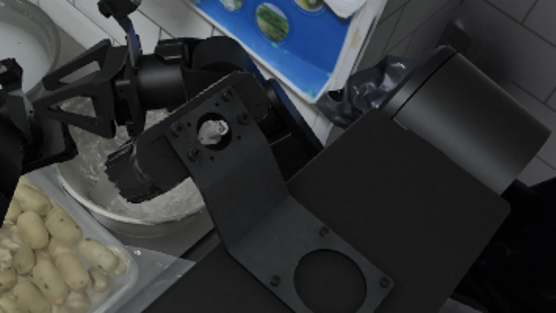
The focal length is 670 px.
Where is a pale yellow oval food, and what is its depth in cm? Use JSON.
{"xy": [57, 290], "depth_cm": 83.9}
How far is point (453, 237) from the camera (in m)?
0.397
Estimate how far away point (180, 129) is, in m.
0.338
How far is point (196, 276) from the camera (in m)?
0.343
